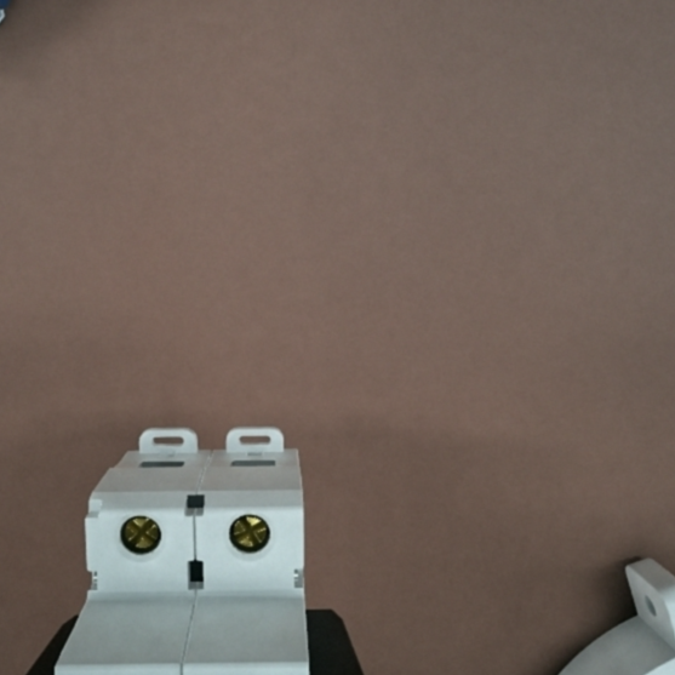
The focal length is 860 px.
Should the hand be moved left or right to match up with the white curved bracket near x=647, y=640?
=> Right.
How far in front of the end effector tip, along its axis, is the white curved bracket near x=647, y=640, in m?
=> Approximately 0.064m.
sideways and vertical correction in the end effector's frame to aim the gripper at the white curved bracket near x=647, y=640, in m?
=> Right by 0.113m; down by 0.027m.
